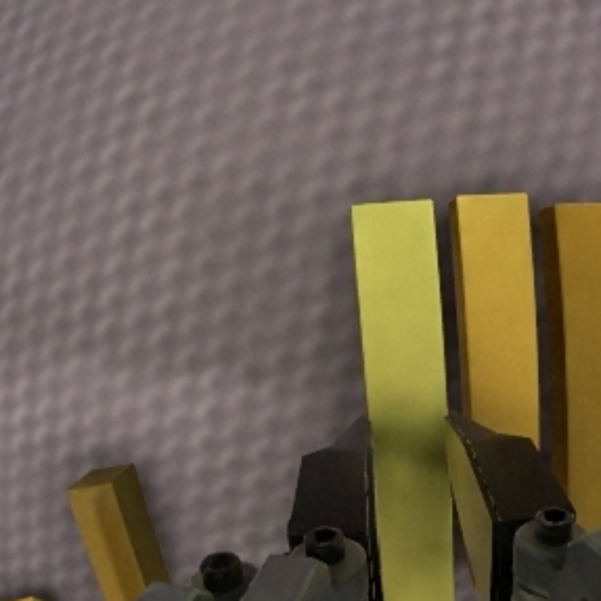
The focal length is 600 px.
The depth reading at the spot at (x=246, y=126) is 16 cm.
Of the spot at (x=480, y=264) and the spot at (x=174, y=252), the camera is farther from the spot at (x=174, y=252).
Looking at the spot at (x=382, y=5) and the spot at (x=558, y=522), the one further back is the spot at (x=382, y=5).
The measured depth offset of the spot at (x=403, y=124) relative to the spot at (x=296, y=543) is 7 cm.
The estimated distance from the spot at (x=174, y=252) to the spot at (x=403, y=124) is 7 cm.
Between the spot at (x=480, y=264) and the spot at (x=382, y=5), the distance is 8 cm.
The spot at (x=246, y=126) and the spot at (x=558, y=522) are 12 cm apart.
